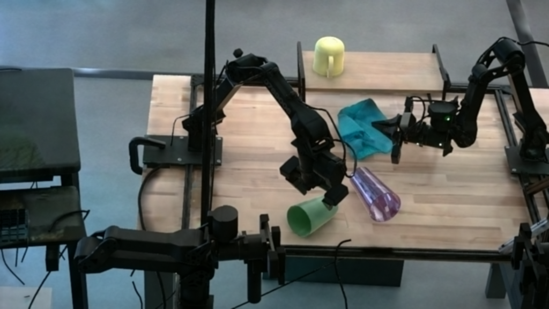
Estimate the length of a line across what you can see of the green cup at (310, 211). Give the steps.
Actual size ≈ 7.5 cm
Opposite edges: (303, 201), (320, 225)
Size in pixels = √((320 - 303)² + (225 - 201)²) = 29 px
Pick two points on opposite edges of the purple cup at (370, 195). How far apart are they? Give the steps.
Actual size ≈ 7.8 cm
Opposite edges: (363, 204), (383, 183)
Size in pixels = √((383 - 363)² + (204 - 183)²) = 29 px
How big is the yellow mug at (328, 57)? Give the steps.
Actual size ≈ 11.5 cm
Opposite edges: (327, 77), (330, 37)
Size in pixels = √((330 - 327)² + (77 - 37)²) = 40 px
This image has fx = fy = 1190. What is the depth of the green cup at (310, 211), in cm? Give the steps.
Depth = focal length · actual size / size in pixels = 1190 · 7.5 / 29 = 307.8 cm
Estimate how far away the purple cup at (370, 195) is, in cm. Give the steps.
Depth = focal length · actual size / size in pixels = 1190 · 7.8 / 29 = 320.1 cm
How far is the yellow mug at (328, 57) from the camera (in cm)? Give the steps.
Depth = focal length · actual size / size in pixels = 1190 · 11.5 / 40 = 342.1 cm
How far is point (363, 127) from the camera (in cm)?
339.4
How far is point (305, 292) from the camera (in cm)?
403.1
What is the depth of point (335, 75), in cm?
336.0
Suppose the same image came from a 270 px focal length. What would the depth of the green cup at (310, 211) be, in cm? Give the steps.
Depth = focal length · actual size / size in pixels = 270 · 7.5 / 29 = 69.8 cm
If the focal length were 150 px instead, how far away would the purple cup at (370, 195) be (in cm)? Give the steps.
Depth = focal length · actual size / size in pixels = 150 · 7.8 / 29 = 40.3 cm
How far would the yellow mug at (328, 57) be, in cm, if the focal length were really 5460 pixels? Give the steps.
Depth = focal length · actual size / size in pixels = 5460 · 11.5 / 40 = 1569.8 cm
